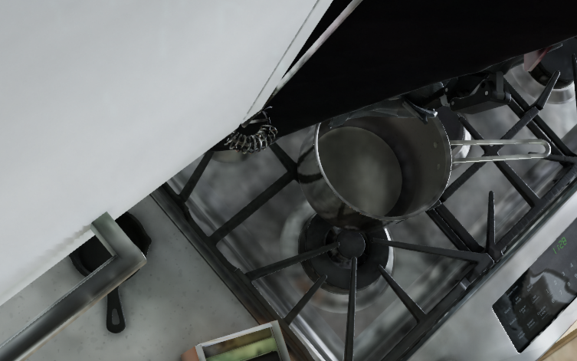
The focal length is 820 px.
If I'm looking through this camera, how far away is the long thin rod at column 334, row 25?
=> Measured from the camera, the long thin rod at column 334, row 25 is 46.3 cm away.
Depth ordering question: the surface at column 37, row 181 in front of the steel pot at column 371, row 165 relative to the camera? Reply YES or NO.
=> YES
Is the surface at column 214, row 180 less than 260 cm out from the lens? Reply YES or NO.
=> YES
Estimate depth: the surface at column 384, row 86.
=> From the viewpoint of this photo, the surface at column 384, row 86 is 59.2 cm away.
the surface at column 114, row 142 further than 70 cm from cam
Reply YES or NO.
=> NO
